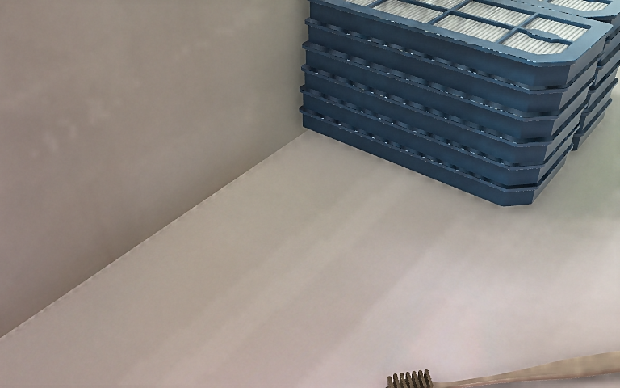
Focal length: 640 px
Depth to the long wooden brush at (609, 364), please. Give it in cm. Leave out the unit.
34.3
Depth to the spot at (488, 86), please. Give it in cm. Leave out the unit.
43.0
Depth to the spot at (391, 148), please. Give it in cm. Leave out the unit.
50.3
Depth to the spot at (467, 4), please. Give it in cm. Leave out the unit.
48.4
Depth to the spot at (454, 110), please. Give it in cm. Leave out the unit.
45.2
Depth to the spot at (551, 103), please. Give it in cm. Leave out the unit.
41.8
